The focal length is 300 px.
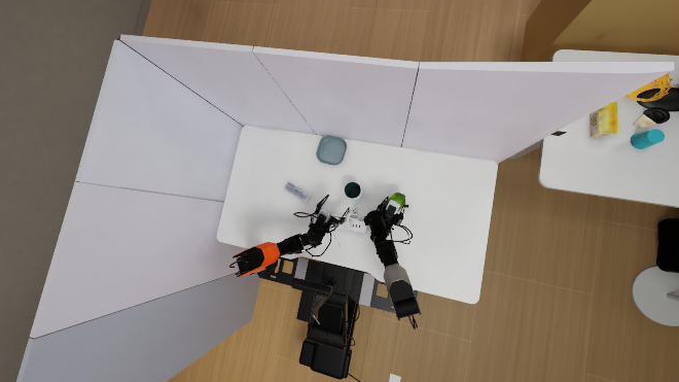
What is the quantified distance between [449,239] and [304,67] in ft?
3.045

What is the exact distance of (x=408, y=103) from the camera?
850 mm

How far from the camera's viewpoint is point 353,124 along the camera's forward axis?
1151 millimetres

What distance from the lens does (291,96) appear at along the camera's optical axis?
0.973 metres

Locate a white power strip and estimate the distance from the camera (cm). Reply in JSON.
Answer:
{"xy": [354, 224], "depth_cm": 132.5}

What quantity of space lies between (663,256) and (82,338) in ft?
8.828

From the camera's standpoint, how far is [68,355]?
824 mm

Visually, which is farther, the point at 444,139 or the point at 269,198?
the point at 269,198

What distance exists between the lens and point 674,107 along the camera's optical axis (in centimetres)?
119.2

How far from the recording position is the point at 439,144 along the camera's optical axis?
1.208 meters

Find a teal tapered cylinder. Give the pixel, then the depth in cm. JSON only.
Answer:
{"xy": [649, 140], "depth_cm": 115.9}

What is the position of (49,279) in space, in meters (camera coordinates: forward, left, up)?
(0.736, 0.744, -0.226)

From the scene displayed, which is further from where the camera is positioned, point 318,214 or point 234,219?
point 234,219

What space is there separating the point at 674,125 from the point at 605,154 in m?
0.262

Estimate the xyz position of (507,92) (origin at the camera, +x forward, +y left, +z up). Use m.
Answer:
(0.712, -0.391, 0.232)

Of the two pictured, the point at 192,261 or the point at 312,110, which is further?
the point at 192,261

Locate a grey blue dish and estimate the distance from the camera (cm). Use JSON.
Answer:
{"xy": [329, 154], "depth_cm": 140.3}

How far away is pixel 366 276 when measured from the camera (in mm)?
1423

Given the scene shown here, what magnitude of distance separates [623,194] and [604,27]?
0.828 m

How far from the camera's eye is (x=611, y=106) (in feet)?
3.949
